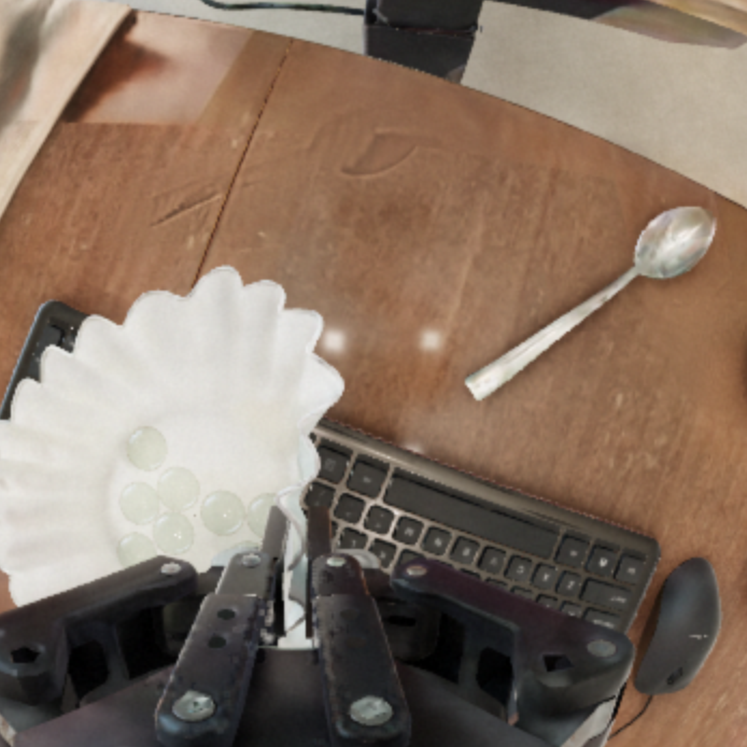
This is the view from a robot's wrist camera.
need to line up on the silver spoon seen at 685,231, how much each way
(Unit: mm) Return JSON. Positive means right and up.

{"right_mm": 259, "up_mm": 121}

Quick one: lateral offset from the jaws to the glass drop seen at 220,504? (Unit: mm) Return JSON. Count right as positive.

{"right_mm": -30}

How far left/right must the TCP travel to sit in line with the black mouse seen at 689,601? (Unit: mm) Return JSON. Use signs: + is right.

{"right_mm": 257}

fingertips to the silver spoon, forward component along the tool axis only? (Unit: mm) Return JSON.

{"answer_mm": 159}

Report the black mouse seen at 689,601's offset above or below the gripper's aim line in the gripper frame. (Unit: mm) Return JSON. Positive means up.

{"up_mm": -128}

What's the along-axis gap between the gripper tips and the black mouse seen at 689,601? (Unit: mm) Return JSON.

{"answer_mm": 109}

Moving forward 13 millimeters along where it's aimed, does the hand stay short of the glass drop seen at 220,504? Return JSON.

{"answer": true}

